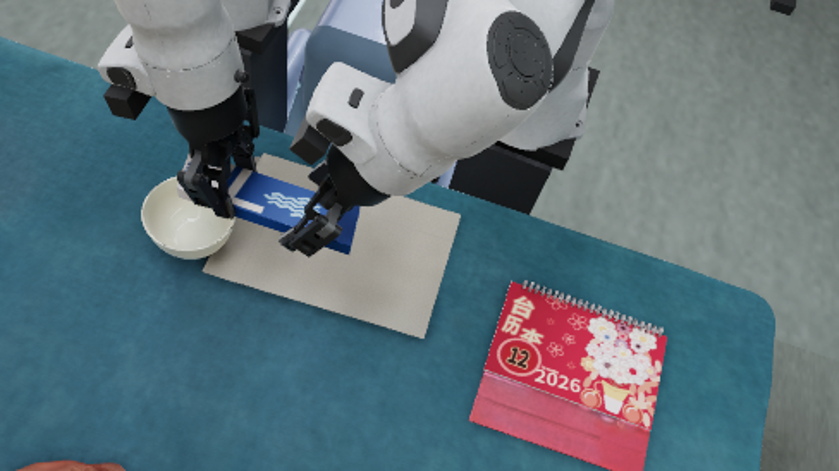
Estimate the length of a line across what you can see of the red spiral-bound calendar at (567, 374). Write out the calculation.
True size ~ 21.7 cm
Endpoints: (490, 349), (654, 404)
Size in pixels = sqrt((654 - 490)**2 + (404 - 349)**2) = 173 px
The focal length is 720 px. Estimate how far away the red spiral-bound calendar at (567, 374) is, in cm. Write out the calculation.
Depth = focal length * true size / size in pixels = 720 * 21.7 / 173 = 90.3 cm
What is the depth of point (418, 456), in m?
0.857
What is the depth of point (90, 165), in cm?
100.4
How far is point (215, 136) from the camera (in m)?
0.695
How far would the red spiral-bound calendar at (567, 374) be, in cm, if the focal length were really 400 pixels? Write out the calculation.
Depth = focal length * true size / size in pixels = 400 * 21.7 / 173 = 50.2 cm
